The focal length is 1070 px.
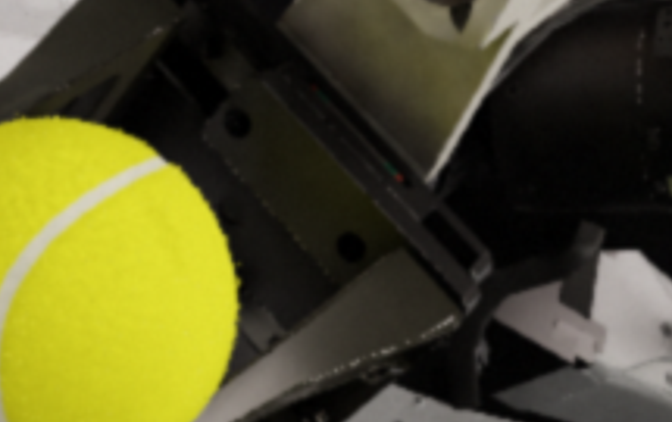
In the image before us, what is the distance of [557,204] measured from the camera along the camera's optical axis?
30.2 centimetres

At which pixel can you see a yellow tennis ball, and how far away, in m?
(23, 320), 0.153 m

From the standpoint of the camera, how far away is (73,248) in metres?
0.16

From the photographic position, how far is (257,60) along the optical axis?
24.6 cm

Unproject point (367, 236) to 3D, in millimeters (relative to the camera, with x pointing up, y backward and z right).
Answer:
(-5, -226, 6)

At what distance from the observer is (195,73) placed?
0.26 meters

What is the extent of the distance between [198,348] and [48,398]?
2.6 centimetres

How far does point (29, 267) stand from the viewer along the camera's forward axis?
15.5 cm

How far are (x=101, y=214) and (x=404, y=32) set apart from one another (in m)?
0.09

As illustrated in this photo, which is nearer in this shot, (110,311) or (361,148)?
(110,311)

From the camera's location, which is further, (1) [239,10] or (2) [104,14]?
(1) [239,10]

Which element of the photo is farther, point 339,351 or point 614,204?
point 614,204

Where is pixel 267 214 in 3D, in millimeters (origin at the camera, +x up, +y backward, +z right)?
(-1, -244, -16)

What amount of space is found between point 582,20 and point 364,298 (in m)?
0.12

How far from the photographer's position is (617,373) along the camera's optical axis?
370 millimetres

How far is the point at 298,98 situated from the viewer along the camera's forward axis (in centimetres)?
23.1

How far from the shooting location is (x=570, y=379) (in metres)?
0.37

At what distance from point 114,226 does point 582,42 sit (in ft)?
0.54
